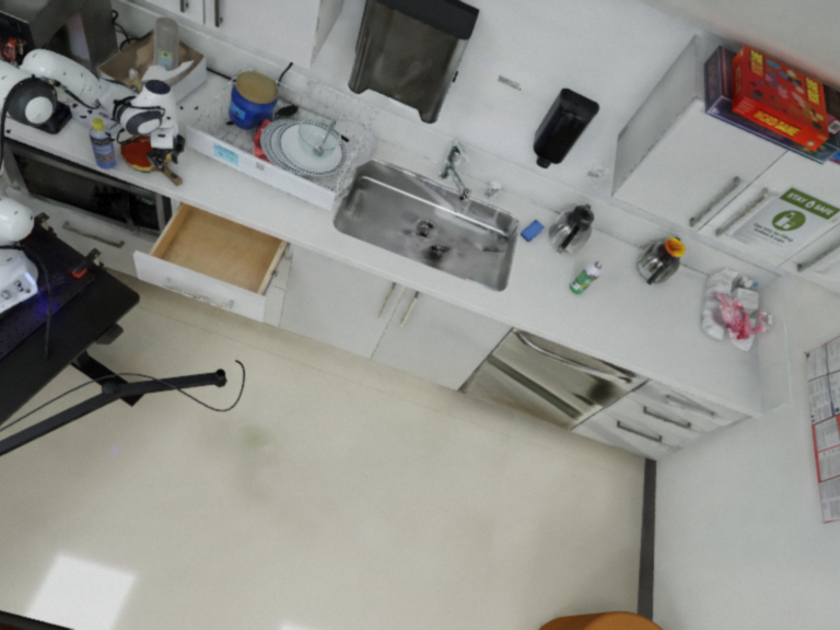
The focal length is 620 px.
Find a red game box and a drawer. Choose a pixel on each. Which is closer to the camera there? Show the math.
Red game box: at (788, 103), depth ≈ 168.8 cm
Drawer: at (641, 387), depth ≈ 257.5 cm
Depths: 168.8 < 257.5
Closer to the camera: red game box
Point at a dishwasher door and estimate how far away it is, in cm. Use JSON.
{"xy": [560, 388], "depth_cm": 275.9}
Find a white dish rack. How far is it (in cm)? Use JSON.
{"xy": [222, 150], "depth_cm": 219.5}
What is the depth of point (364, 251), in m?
2.308
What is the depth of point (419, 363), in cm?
287.7
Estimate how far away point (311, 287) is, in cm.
253.9
